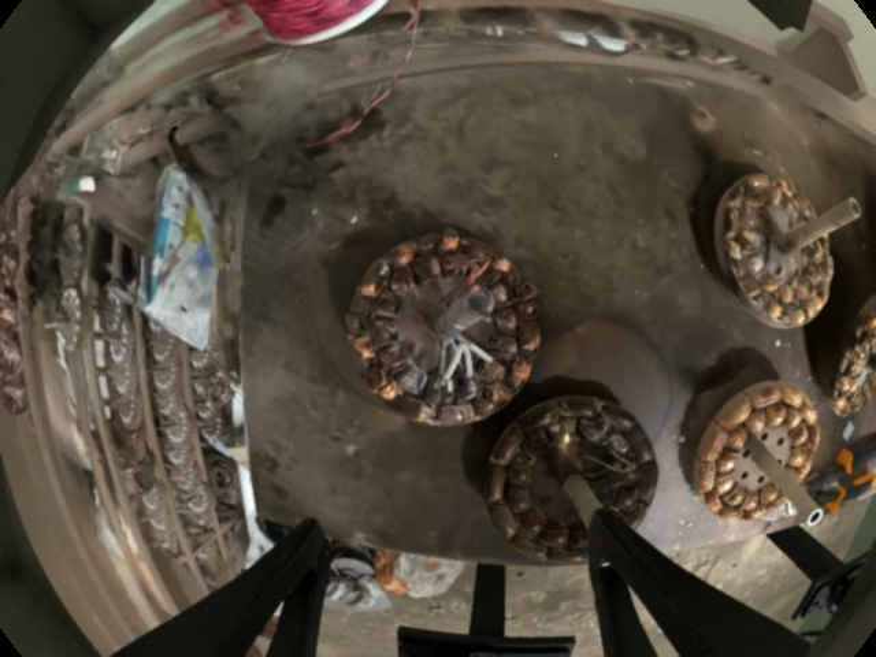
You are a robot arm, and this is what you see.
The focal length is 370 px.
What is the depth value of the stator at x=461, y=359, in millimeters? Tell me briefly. The depth of the stator at x=461, y=359 is 262 millimeters.
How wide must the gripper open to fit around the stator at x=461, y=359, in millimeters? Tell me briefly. The width of the stator at x=461, y=359 is 138 millimeters.
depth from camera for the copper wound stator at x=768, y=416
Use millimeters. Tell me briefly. Looking through the camera, the copper wound stator at x=768, y=416 is about 221 millimeters away.
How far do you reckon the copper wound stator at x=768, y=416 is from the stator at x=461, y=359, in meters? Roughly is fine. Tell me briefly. Straight-line distance, the copper wound stator at x=768, y=416 to the stator at x=461, y=359: 0.28 meters.
